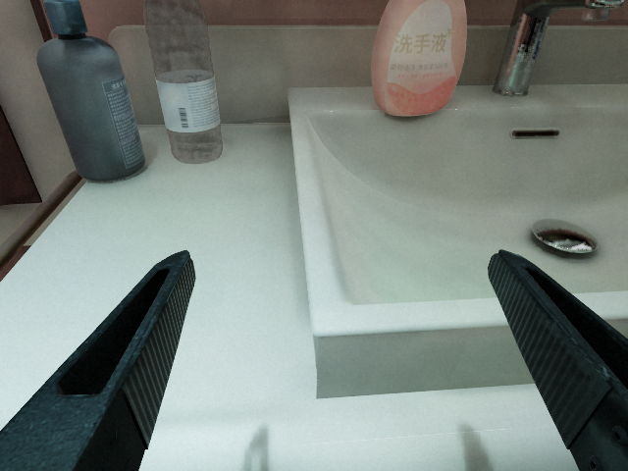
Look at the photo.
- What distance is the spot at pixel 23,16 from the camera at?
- The spot at pixel 23,16 has a depth from the camera of 48.0 cm.
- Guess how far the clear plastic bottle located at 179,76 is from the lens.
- The clear plastic bottle located at 179,76 sits 40.5 cm from the camera.
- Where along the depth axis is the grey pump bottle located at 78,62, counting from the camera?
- From where the picture was taken, the grey pump bottle located at 78,62 is about 36.0 cm away.
